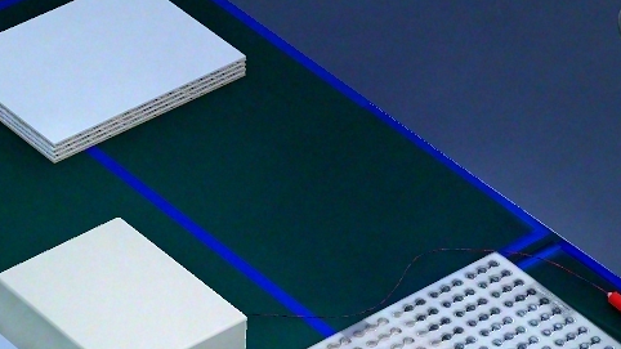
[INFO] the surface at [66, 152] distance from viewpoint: 4.7 metres
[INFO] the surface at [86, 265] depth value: 4.4 metres
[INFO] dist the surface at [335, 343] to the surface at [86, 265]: 0.3 metres
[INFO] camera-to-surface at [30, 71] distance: 4.8 metres
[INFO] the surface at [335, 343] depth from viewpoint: 4.5 metres
